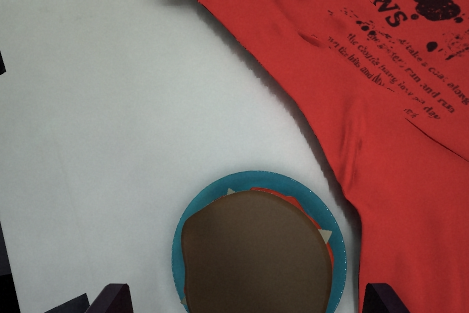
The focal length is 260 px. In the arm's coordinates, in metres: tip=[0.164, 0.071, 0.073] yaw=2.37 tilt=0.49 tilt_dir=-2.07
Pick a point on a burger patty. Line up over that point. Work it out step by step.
Burger patty: pixel (240, 235)
Where the gripper would land: (252, 279)
Gap right in the picture ≈ -0.005 m
Gap up in the picture ≈ 0.018 m
Picture right, in the arm's axes = (cos(yaw), sin(yaw)) = (cos(2.37), sin(2.37)) = (-0.717, 0.697)
Picture up, in the arm's axes = (-sin(yaw), cos(yaw)) = (-0.697, -0.717)
Move = gap right × picture right + gap up × picture up = -0.005 × (-0.717, 0.697) + 0.018 × (-0.697, -0.717) = (-0.009, -0.016) m
New position = tip + move = (0.164, 0.071) + (-0.009, -0.016) = (0.155, 0.055) m
Distance to move = √((-0.009)² + (-0.016)²) = 0.018 m
Lined up before the move (within 0.02 m)? 0.018 < 0.02, so yes
